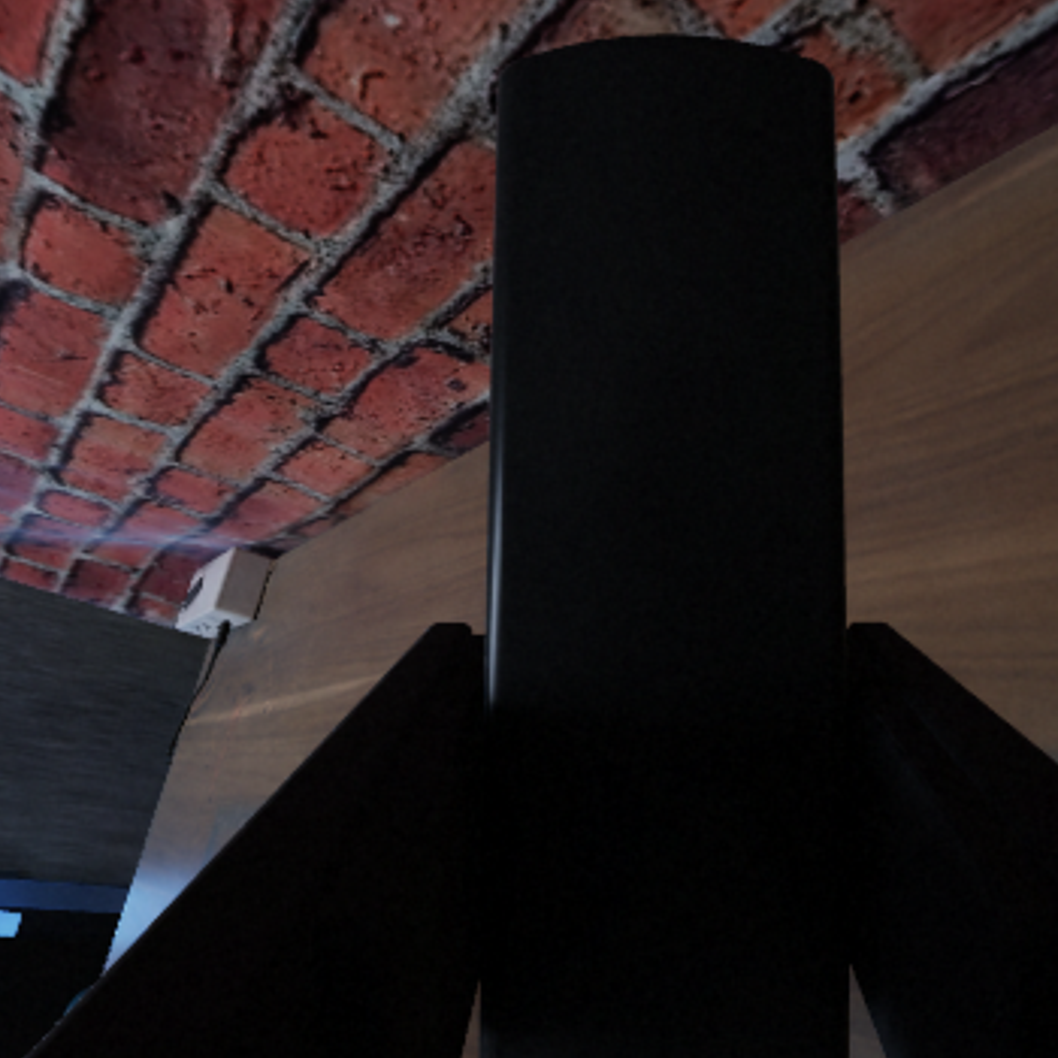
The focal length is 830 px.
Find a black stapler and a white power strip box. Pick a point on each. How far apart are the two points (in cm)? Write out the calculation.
Black stapler: at (705, 856), depth: about 5.8 cm
White power strip box: at (231, 600), depth: about 88.3 cm
Gap in the image plane: about 43.3 cm
Depth gap = 88.3 - 5.8 = 82.5 cm
Straight-line distance = sqrt(gap in the image plane^2 + depth gap^2) = sqrt(43.3^2 + 82.5^2) = 93.2 cm
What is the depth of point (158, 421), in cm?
65.1
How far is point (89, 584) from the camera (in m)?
1.041
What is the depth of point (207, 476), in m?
0.730
